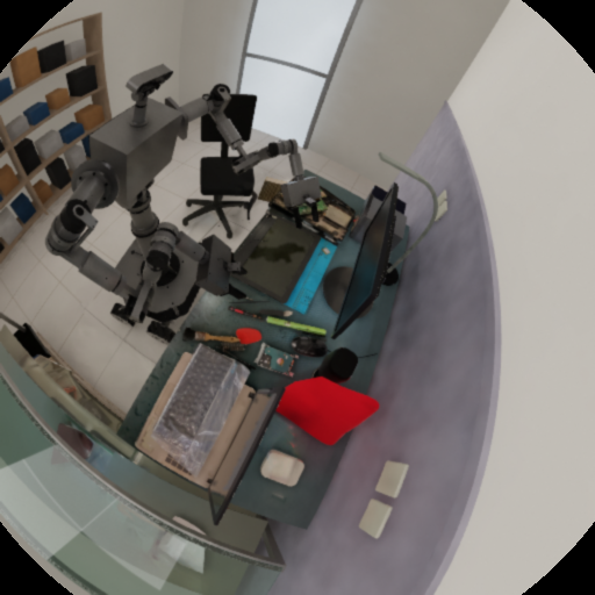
[request] Quick one: depth of the blue silicone work mat at pixel (316, 273)?
[reply] Approximately 991 millimeters.
[request] Between the black office chair at pixel (215, 185) and the black laptop screen at pixel (266, 269), what's the distance?
[reply] About 1082 millimeters.
[request] Answer this for the image: the bright green tube at pixel (317, 332) closer to the camera than the spot at (324, 193)? True or false?
[reply] True.
[request] depth of the red sheet at pixel (328, 420)
[reply] It's about 674 millimeters away.
[request] How much deeper does the black office chair at pixel (215, 185) sit in the image than the black laptop screen at pixel (266, 269)?
[reply] The black office chair at pixel (215, 185) is farther by 695 millimeters.
